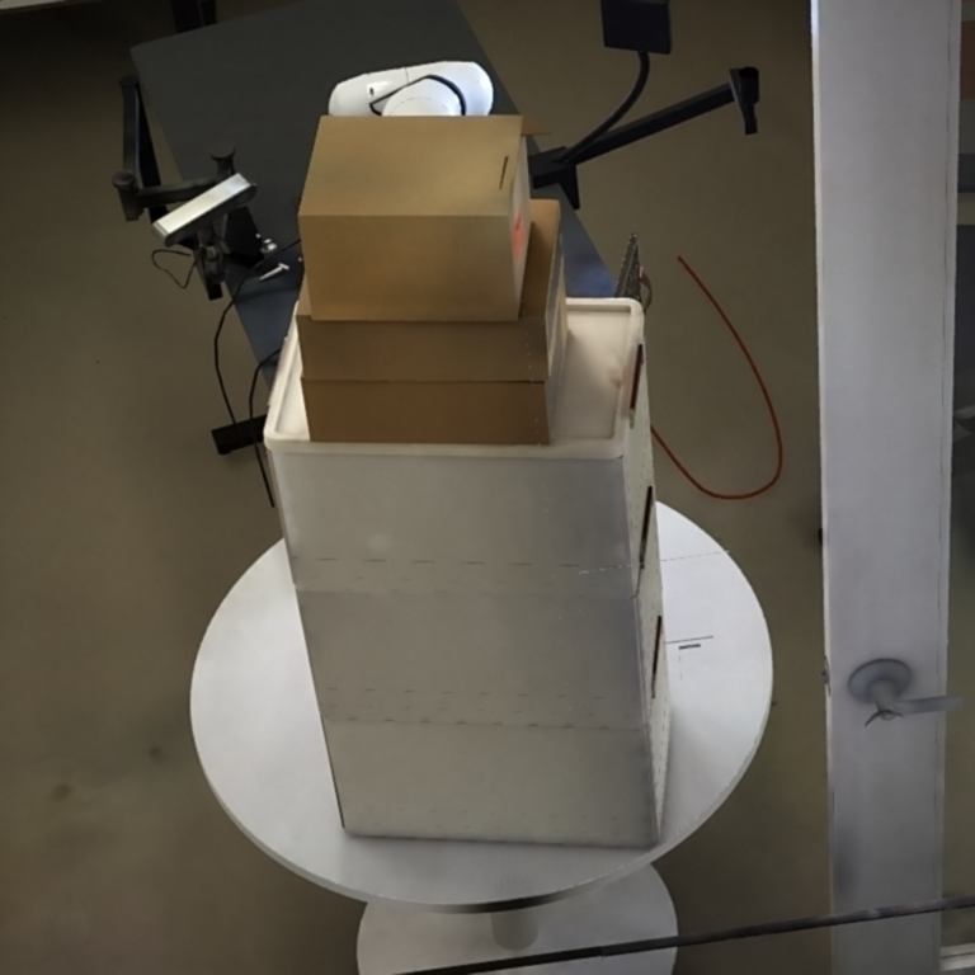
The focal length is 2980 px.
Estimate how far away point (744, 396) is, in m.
6.117
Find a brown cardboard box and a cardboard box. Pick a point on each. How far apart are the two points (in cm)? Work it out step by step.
Brown cardboard box: at (508, 414), depth ≈ 380.5 cm
Cardboard box: at (373, 255), depth ≈ 364.2 cm
Difference across the image ≈ 25.2 cm
Depth difference = 380.5 - 364.2 = 16.3 cm
Total distance = √(difference across the image² + depth difference²) = √(25.2² + 16.3²) = 30.0 cm
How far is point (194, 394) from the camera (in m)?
6.283
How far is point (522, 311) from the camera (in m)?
3.704
